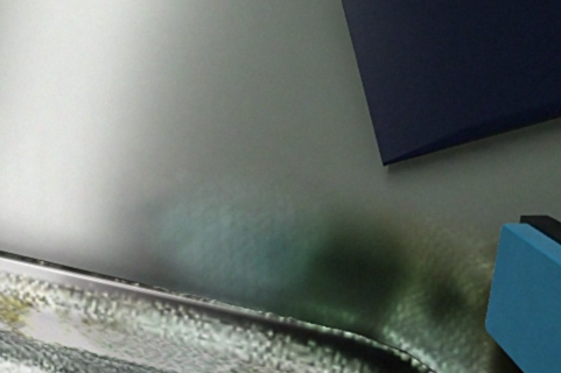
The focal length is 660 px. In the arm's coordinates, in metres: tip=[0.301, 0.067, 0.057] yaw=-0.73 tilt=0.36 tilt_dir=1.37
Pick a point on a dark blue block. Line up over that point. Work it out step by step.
Dark blue block: at (432, 70)
Spot straight below the gripper: (240, 262)
Offset right in the picture ≈ 0.036 m
Offset up in the picture ≈ 0.035 m
Picture right, in the arm's axes = (cos(yaw), sin(yaw)) = (cos(-0.73), sin(-0.73)) = (0.745, -0.667)
Picture up, in the arm's axes = (-sin(yaw), cos(yaw)) = (0.667, 0.745)
Move = offset right × picture right + offset up × picture up = 0.036 × (0.745, -0.667) + 0.035 × (0.667, 0.745) = (0.050, 0.002) m
Goal = tip + move = (0.301, 0.067) + (0.050, 0.002) = (0.351, 0.069) m
Distance to move = √(0.050² + 0.002²) = 0.050 m
Lined up before moving (within 0.02 m)? 0.050 ≥ 0.02, so no
